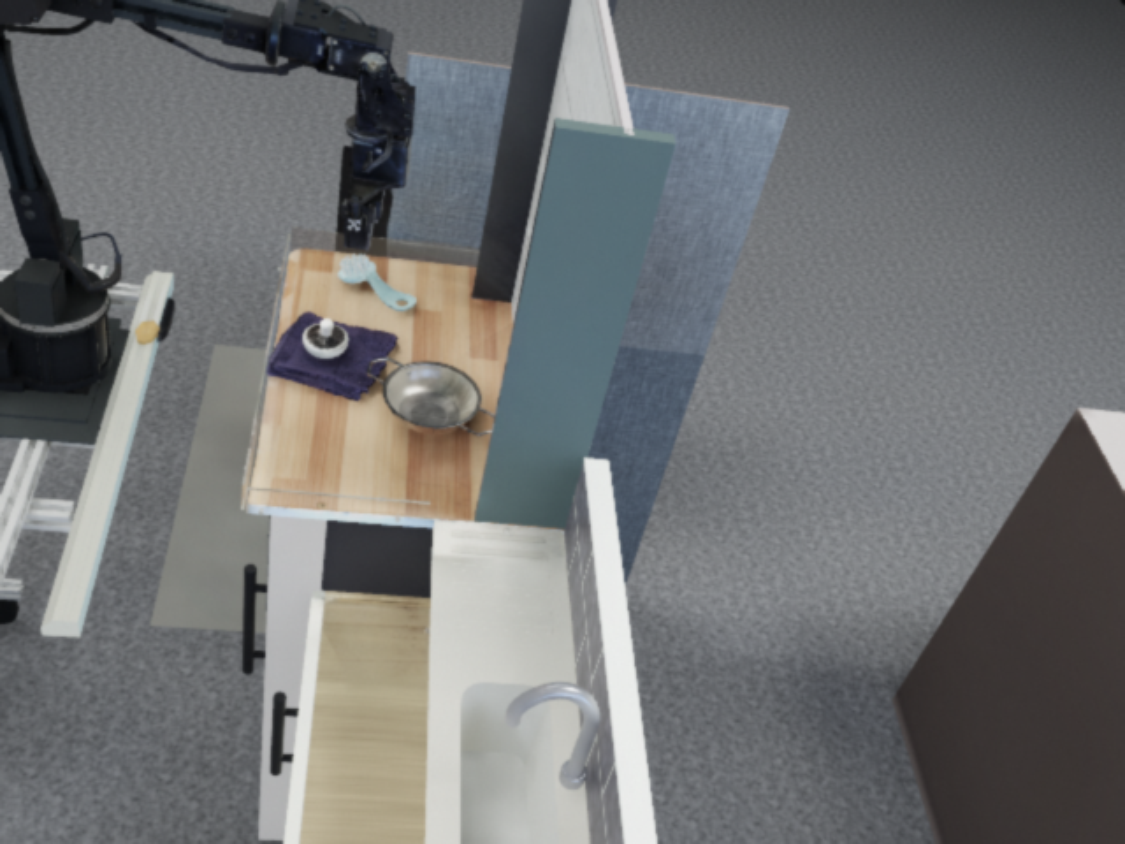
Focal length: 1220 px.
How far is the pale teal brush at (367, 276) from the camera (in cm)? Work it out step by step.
True size ≈ 9.6 cm
Endpoints: (341, 261), (416, 303)
Size in pixels = sqrt((416 - 341)^2 + (303 - 261)^2) = 86 px
Depth = focal length * true size / size in pixels = 1220 * 9.6 / 86 = 136.2 cm
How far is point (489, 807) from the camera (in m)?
1.02
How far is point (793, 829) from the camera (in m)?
1.64
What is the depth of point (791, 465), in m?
2.18
